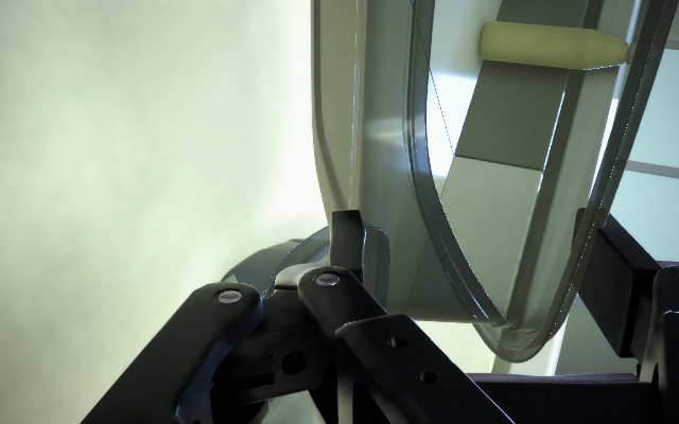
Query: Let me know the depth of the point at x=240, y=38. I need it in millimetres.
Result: 318
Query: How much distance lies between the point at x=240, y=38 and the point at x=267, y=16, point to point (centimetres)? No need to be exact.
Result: 3
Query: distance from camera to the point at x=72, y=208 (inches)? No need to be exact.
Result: 9
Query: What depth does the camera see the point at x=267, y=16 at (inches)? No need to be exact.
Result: 13
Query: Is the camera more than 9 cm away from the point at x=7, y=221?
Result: yes
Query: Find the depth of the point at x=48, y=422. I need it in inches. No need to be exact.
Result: 10
